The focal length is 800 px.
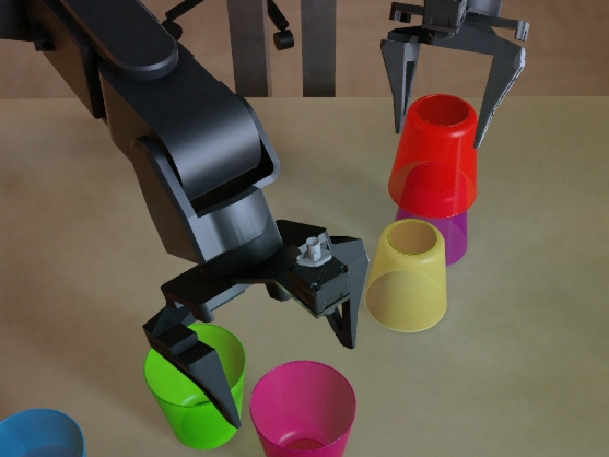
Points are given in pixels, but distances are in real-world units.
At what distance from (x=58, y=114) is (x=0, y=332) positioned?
33.6cm

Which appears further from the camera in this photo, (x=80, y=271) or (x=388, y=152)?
(x=388, y=152)

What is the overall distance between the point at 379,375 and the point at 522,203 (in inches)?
10.68

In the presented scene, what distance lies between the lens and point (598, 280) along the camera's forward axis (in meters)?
0.765

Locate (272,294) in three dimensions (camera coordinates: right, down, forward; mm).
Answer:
(-20, 43, 514)

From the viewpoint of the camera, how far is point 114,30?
50.0cm

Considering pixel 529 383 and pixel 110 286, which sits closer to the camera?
pixel 529 383

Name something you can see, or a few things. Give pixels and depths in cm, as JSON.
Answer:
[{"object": "red plastic cup", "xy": [419, 180], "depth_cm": 65.7}, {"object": "pink plastic cup", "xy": [303, 428], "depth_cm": 65.0}, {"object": "yellow plastic cup", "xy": [412, 243], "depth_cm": 68.8}]

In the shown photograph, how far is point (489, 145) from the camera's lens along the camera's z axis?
91.3 cm

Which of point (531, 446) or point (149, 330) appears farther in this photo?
point (531, 446)

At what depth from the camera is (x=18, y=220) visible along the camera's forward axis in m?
0.840

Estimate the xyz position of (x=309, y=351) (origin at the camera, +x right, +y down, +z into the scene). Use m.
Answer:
(0.005, 0.110, 0.712)

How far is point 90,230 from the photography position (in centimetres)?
82.7

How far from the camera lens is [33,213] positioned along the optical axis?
847mm

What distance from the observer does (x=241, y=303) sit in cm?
75.3

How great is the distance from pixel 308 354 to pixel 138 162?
293 mm

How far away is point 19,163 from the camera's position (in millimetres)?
907

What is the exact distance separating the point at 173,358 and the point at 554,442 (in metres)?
0.335
